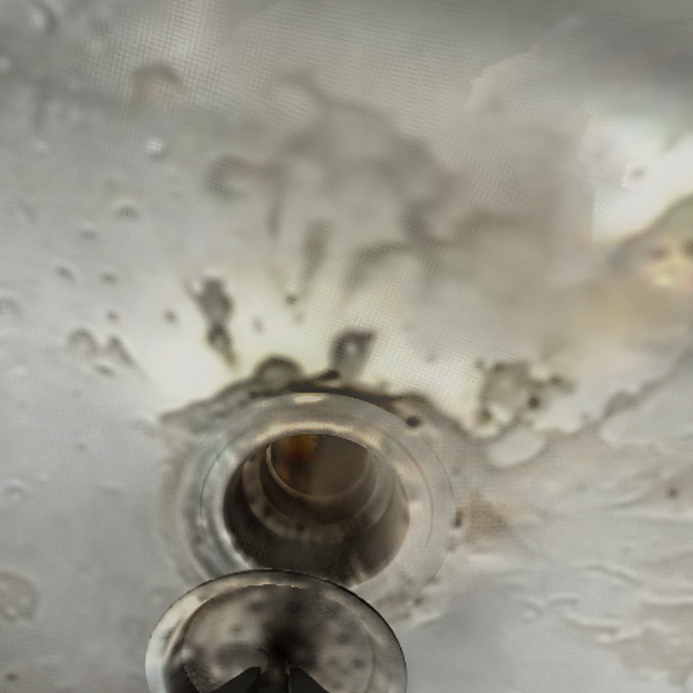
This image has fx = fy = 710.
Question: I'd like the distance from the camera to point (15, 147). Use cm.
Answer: I'd estimate 18.4 cm.

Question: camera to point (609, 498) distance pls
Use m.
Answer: I'd say 0.236 m.

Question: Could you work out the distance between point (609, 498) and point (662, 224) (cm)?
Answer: Close to 9.1 cm.

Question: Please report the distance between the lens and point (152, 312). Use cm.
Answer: Looks like 20.9 cm.

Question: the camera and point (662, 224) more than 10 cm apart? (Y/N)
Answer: Y

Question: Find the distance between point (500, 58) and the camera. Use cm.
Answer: Maybe 16.4 cm.

